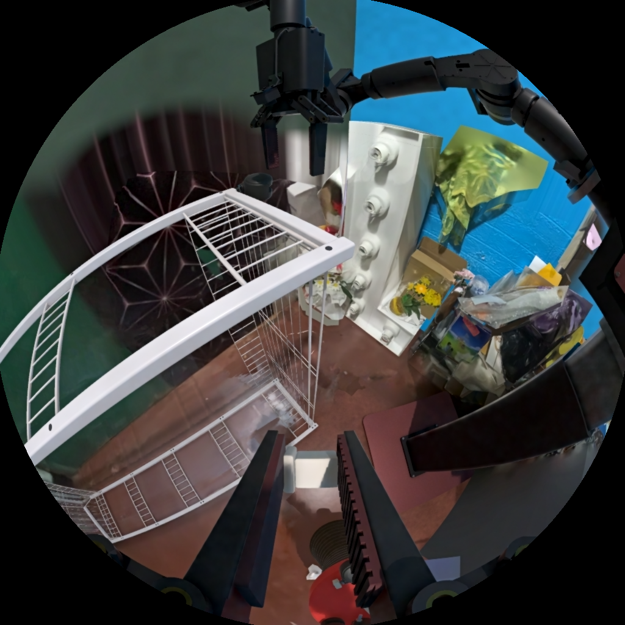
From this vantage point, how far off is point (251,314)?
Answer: 15.7 cm.
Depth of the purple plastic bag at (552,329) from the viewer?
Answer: 39.7 cm.
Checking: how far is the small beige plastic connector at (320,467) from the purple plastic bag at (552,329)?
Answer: 83.6 cm.
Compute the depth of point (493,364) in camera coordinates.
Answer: 60.8 cm.
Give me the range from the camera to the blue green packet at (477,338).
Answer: 64.9 cm.
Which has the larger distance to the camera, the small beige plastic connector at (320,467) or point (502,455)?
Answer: Point (502,455).
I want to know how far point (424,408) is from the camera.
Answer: 84.4 cm.
